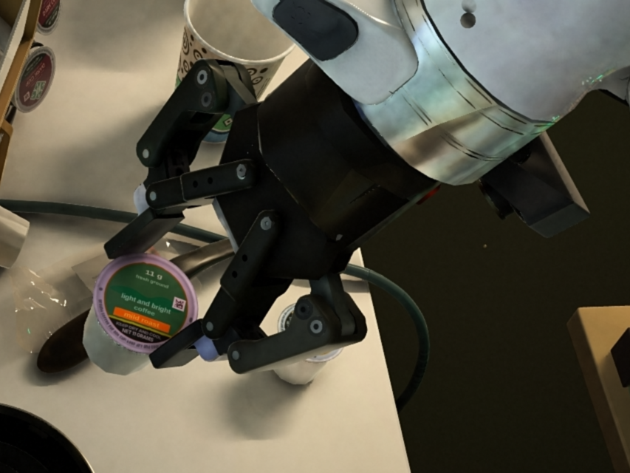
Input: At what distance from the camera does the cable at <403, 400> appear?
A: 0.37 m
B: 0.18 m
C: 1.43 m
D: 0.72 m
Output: C
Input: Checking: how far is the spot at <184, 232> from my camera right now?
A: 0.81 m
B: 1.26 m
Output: B
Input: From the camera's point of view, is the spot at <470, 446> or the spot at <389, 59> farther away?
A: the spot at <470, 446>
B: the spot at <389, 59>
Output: A
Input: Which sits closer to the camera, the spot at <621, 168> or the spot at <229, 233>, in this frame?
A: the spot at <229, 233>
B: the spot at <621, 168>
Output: A
